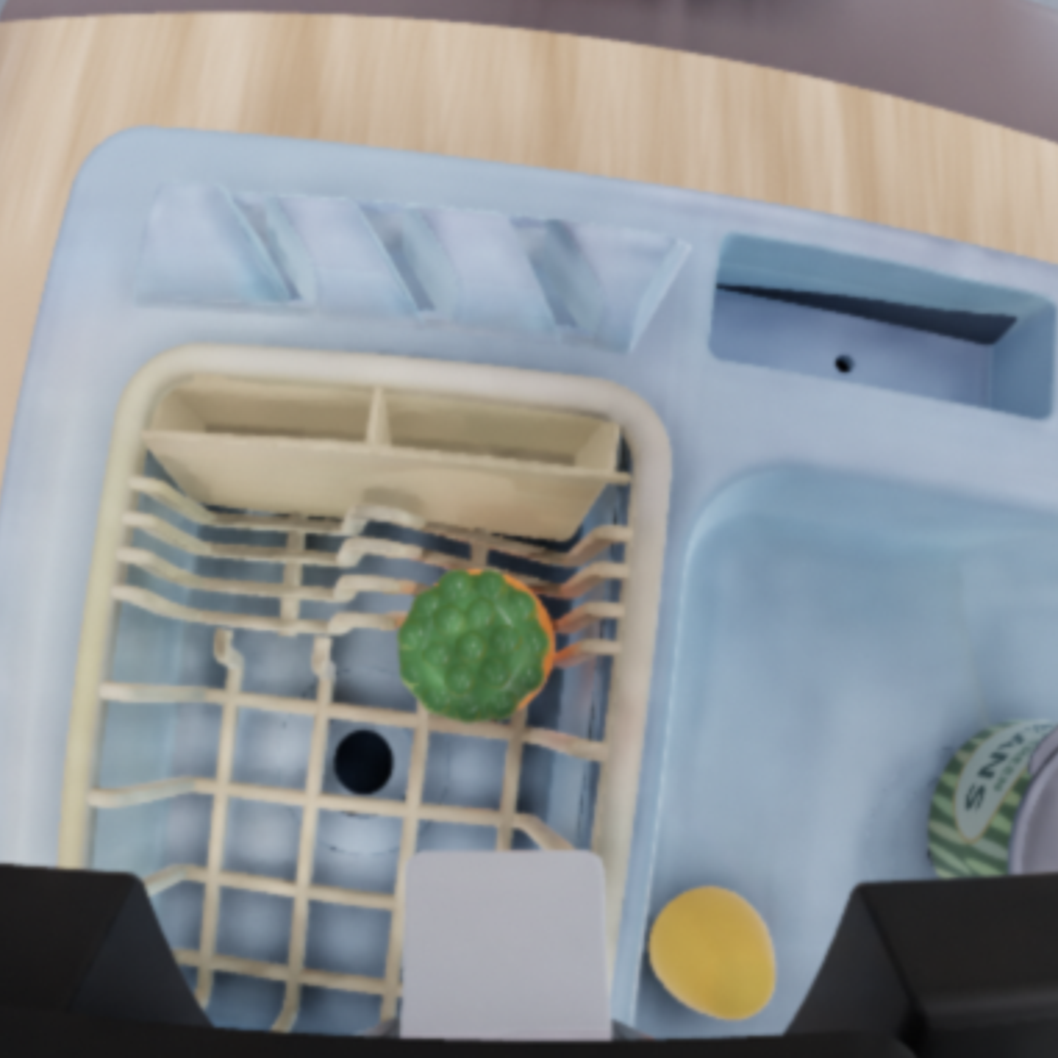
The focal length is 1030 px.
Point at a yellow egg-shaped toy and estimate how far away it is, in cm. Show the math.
Pixel: (715, 923)
Opposite edges: (675, 996), (757, 914)
Size in pixels = √((757 − 675)² + (996 − 914)²) = 116 px
Real size ≈ 3.1 cm
Depth = focal length × real size / size in pixels = 1030 × 3.1 / 116 = 27.5 cm
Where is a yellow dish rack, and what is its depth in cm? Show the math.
Pixel: (298, 401)
Opposite edges: (75, 663), (643, 727)
Size in pixels = √((643 − 75)² + (727 − 663)²) = 572 px
Real size ≈ 12.8 cm
Depth = focal length × real size / size in pixels = 1030 × 12.8 / 572 = 23.0 cm
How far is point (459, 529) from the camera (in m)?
0.26
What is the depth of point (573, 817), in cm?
23.9
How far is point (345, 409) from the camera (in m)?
0.24
